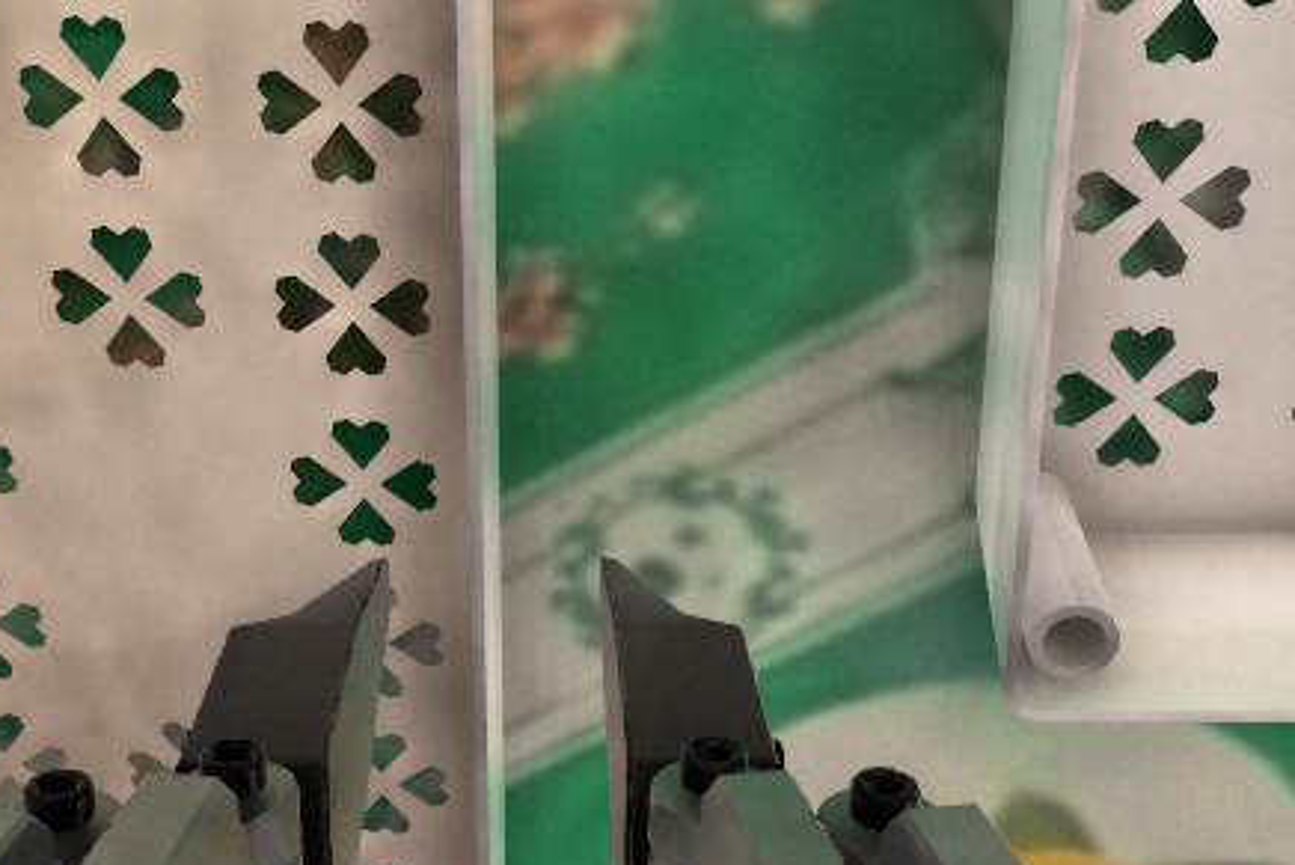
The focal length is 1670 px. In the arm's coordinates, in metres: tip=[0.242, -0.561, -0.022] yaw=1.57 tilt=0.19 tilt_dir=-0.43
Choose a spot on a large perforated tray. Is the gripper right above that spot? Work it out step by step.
Large perforated tray: at (1207, 613)
Going straight down, the gripper lands at: (519, 444)
Offset right in the image ≈ 0.087 m
Offset up in the image ≈ -0.007 m
Image right, in the arm's axes = (cos(yaw), sin(yaw)) = (cos(1.57), sin(1.57)) = (0.001, 1.000)
Image up, in the arm's axes = (-sin(yaw), cos(yaw)) = (-1.000, 0.001)
Move = offset right * image right + offset up * image up = 0.087 * (0.001, 1.000) + (-0.007) * (-1.000, 0.001) = (0.007, 0.087) m
Target = tip + move = (0.242, -0.561) + (0.007, 0.087) = (0.249, -0.474) m
Distance to move = sqrt(0.007^2 + 0.087^2) = 0.087 m
Lined up (within 0.02 m)? 0.087 >= 0.02, so no
